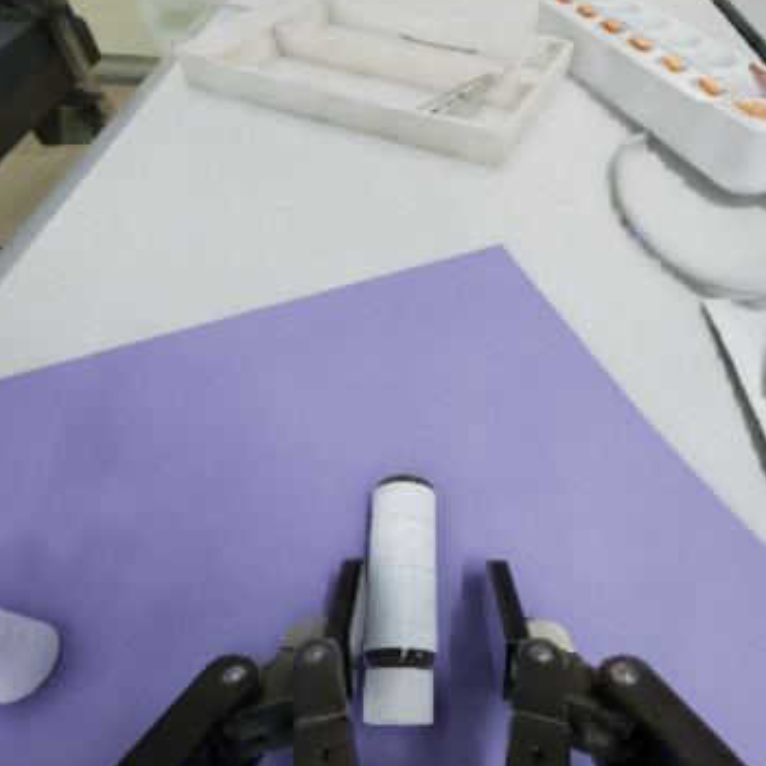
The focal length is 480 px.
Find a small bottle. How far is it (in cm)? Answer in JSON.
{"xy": [401, 640], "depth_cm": 14.6}
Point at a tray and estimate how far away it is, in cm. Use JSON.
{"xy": [314, 75], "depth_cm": 41.8}
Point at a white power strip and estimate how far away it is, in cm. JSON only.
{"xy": [723, 97], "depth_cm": 31.2}
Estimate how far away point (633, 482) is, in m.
0.203
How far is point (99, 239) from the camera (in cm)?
29.1
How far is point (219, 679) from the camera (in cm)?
11.1
